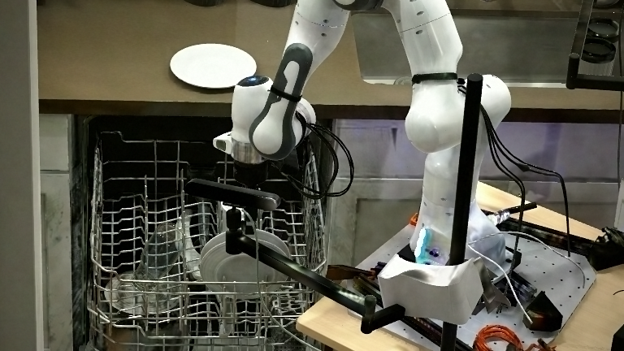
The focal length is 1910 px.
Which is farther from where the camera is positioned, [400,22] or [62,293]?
[62,293]

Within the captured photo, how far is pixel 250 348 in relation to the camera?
4806 mm

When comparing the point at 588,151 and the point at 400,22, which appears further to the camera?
the point at 588,151

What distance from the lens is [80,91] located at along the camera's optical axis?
4.385 meters

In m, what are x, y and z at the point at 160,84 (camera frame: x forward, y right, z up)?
(4.430, -0.352, 0.210)

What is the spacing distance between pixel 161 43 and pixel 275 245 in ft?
2.213

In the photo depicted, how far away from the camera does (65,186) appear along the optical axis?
14.743ft

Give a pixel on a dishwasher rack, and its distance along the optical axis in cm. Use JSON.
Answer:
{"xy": [188, 256], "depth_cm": 446.1}

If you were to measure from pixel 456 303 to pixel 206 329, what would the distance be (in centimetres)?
155.0

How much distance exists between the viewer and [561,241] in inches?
161.34

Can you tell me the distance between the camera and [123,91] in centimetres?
439.6

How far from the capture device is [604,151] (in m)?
4.534

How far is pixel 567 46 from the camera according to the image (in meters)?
4.909

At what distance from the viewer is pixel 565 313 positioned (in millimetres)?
3919

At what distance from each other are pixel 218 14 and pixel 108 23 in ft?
0.901

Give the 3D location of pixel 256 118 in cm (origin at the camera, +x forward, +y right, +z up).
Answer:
(396.3, -11.6, 11.9)

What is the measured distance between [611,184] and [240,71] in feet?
3.054

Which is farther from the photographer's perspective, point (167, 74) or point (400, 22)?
point (167, 74)

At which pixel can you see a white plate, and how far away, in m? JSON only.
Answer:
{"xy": [235, 66], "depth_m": 4.504}
